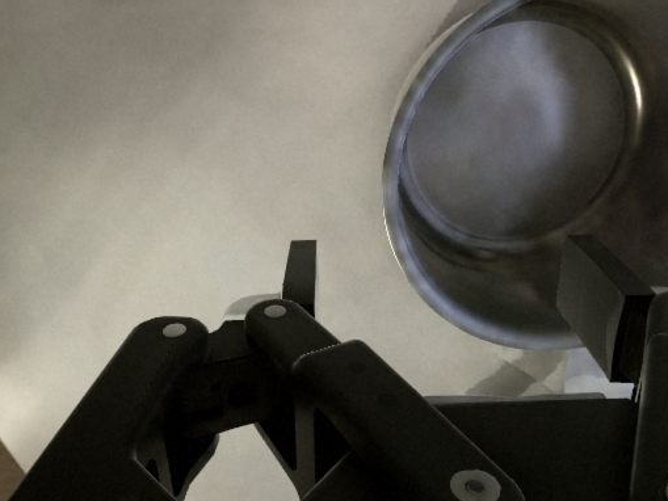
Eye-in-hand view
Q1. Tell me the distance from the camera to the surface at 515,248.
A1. Roughly 0.333 m.

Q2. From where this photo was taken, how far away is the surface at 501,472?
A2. Roughly 0.074 m.

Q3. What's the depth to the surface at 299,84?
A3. Roughly 0.301 m.

